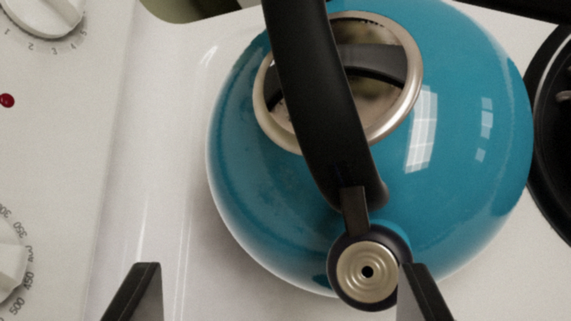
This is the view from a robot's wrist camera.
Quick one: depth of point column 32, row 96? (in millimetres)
333 mm
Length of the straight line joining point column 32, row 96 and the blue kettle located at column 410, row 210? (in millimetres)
218 mm
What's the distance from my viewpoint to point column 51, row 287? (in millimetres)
308 mm
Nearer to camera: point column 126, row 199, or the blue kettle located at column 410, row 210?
the blue kettle located at column 410, row 210
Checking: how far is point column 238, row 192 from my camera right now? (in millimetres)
329 mm
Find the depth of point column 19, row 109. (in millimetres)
324 mm
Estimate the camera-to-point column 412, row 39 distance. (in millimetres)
313 mm
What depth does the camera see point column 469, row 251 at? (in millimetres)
313 mm
